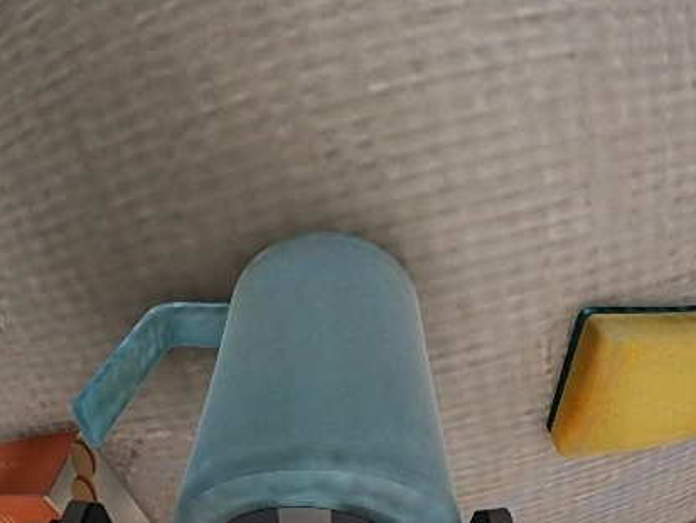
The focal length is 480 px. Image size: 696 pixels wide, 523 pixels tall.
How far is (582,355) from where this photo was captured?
188 millimetres

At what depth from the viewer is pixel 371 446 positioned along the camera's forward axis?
0.289 ft

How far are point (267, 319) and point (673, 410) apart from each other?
0.637ft

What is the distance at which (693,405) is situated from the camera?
0.607 ft

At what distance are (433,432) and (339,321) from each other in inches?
1.50

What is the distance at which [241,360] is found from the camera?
4.68 inches

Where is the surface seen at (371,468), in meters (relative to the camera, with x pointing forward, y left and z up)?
(0.083, -0.005, -0.038)

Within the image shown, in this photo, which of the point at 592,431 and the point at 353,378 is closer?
the point at 353,378

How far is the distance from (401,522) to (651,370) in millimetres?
147

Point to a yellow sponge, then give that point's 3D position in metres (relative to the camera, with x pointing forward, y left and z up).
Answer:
(693, 361), at (0.174, -0.156, -0.042)

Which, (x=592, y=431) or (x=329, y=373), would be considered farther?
(x=592, y=431)

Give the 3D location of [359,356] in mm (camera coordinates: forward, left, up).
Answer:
(114, -3, -23)

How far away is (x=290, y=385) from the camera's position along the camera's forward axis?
0.335ft

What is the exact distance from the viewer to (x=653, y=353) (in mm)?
171

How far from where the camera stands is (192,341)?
0.605 feet

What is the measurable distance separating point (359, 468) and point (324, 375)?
2.7cm

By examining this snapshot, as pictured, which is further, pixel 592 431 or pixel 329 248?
pixel 592 431

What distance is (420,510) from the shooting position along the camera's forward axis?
86mm
